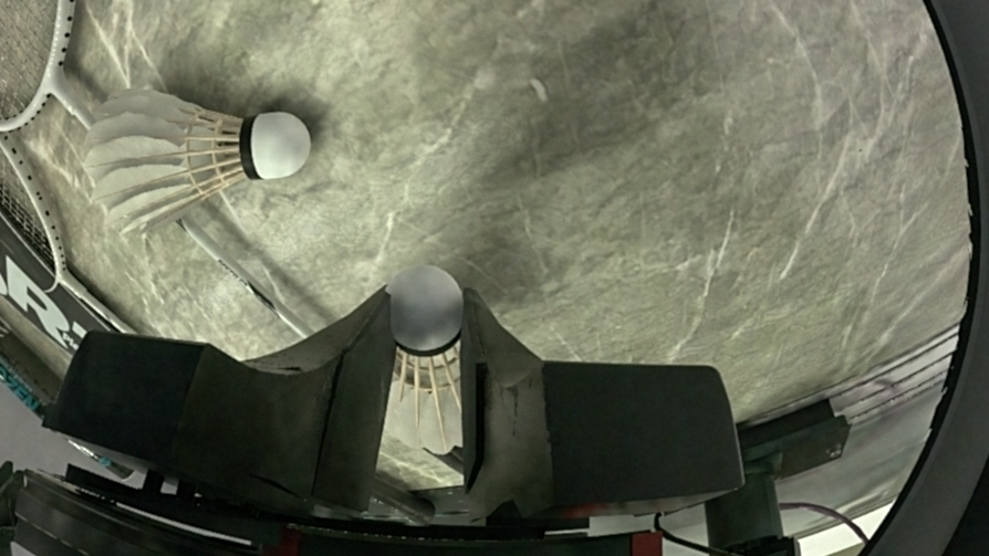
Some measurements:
* **the badminton racket located at 56,74 lateral position vs fingertips:** 19.2 cm to the left
* **tool tip to the badminton racket located at 56,74 along axis:** 7.4 cm
